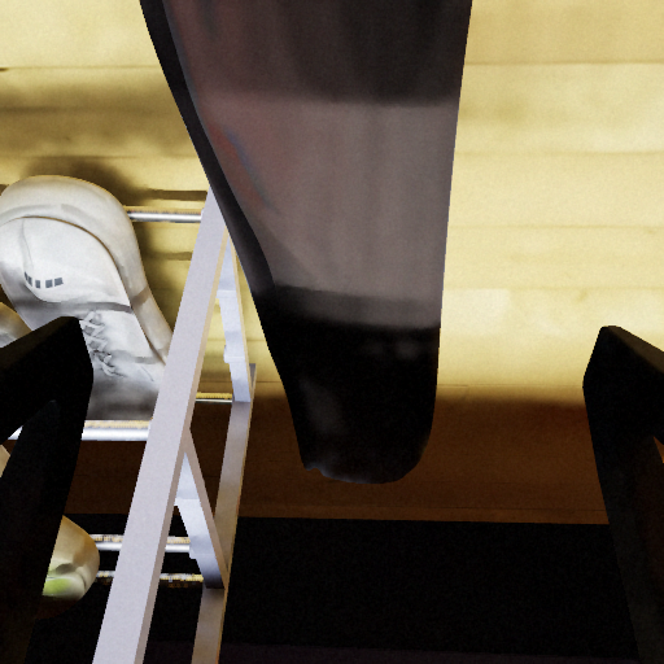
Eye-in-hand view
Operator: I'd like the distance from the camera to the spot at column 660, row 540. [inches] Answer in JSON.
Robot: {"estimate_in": 3.9}
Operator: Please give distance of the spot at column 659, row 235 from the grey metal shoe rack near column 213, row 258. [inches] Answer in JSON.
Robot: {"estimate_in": 12.4}
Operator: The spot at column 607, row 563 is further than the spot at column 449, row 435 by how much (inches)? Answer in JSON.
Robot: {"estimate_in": 9.1}
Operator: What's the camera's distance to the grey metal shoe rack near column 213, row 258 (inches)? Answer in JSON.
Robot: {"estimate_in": 15.9}
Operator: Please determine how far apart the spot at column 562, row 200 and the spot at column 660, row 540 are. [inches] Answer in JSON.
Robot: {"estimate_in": 15.5}
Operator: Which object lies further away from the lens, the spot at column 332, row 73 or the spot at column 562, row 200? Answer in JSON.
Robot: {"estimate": "spot at column 562, row 200"}
